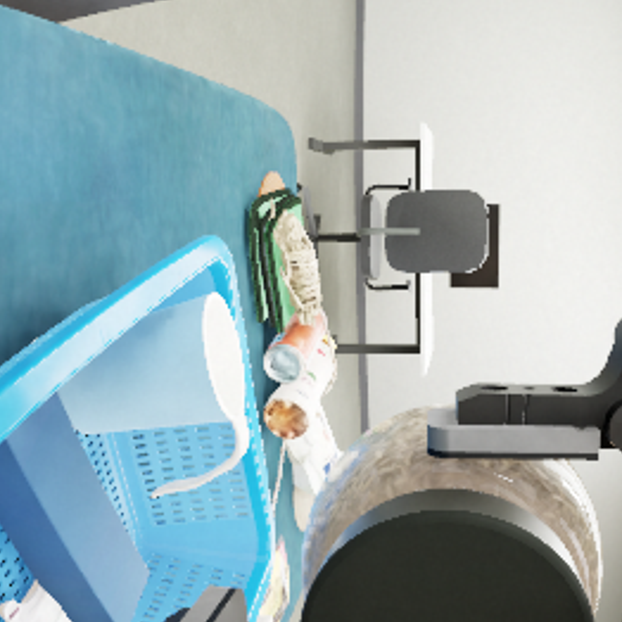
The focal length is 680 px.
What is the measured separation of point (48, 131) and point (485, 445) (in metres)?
0.375

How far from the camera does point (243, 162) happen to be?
78.6 cm

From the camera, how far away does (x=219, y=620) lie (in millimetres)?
118

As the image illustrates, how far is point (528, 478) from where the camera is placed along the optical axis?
146mm

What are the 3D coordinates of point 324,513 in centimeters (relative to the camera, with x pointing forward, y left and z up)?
(16.0, -0.2, -4.9)

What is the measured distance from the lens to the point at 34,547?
0.343m

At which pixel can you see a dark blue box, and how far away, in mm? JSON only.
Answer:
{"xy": [34, 457], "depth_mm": 328}

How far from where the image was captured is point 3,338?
1.227 feet

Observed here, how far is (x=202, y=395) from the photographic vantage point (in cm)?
38.8

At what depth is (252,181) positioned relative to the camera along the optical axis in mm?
821

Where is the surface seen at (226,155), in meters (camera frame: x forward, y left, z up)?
(0.733, 0.094, 0.168)

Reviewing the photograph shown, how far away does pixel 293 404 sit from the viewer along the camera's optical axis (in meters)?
0.832
